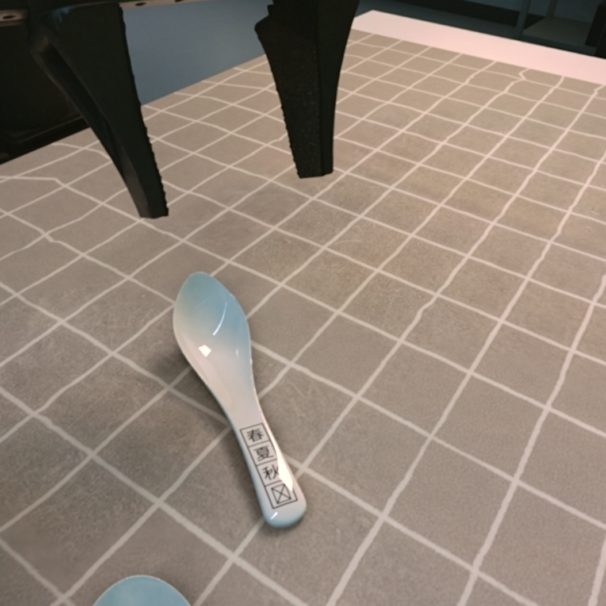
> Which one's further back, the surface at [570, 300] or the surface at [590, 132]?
surface at [590, 132]
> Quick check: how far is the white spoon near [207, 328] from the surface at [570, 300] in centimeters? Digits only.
20.9
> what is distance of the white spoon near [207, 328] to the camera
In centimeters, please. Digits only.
29.8
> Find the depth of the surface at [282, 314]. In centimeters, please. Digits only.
32.2
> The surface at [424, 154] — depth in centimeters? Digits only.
47.7
